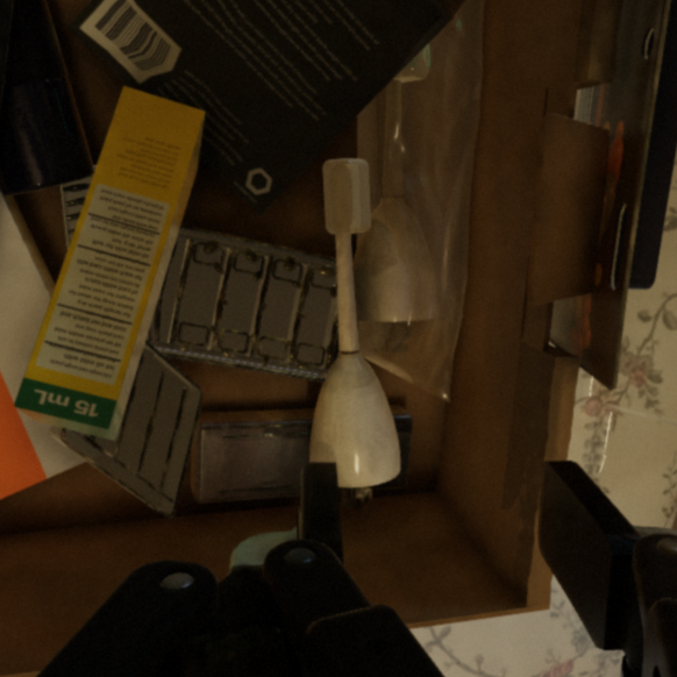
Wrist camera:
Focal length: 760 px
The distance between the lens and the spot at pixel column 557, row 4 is 0.25m.
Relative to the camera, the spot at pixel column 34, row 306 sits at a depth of 0.26m.
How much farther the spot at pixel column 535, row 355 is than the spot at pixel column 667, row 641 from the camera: 0.17m.
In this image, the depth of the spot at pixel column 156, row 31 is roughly 0.26m.
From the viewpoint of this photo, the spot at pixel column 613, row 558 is 0.13m away.
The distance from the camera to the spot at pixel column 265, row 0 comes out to 0.26m.
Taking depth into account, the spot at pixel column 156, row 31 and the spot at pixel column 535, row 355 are 0.17m apart.
